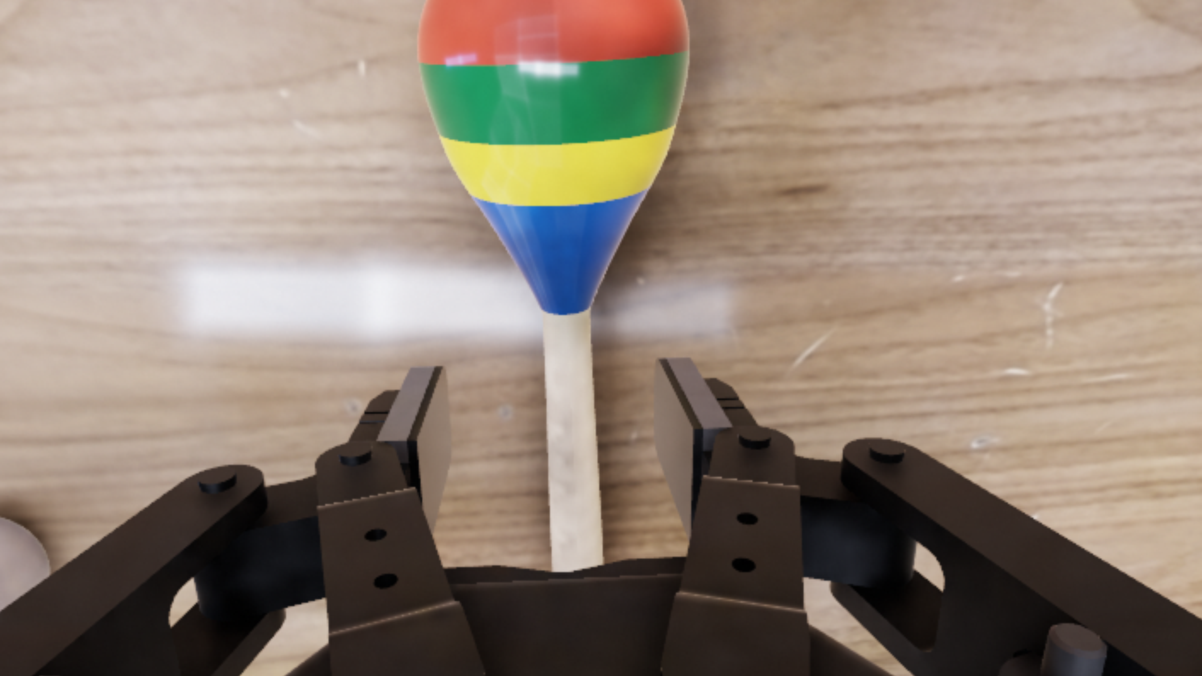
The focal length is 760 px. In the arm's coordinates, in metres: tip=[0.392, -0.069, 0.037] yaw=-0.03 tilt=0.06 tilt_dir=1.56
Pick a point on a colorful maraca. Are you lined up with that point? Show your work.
Colorful maraca: pixel (509, 16)
Spot straight below the gripper: (549, 353)
Offset right in the image ≈ -0.006 m
Offset up in the image ≈ 0.078 m
Image right, in the arm's axes = (cos(yaw), sin(yaw)) = (cos(-0.03), sin(-0.03)) = (1.000, -0.030)
Image up, in the arm's axes = (-sin(yaw), cos(yaw)) = (0.030, 1.000)
Move = offset right · image right + offset up · image up = -0.006 · (1.000, -0.030) + 0.078 · (0.030, 1.000) = (-0.004, 0.078) m
Target = tip + move = (0.392, -0.069) + (-0.004, 0.078) = (0.388, 0.009) m
Length of the move = √((-0.004)² + 0.078²) = 0.078 m
Lined up (within 0.02 m)? 0.078 ≥ 0.02, so no
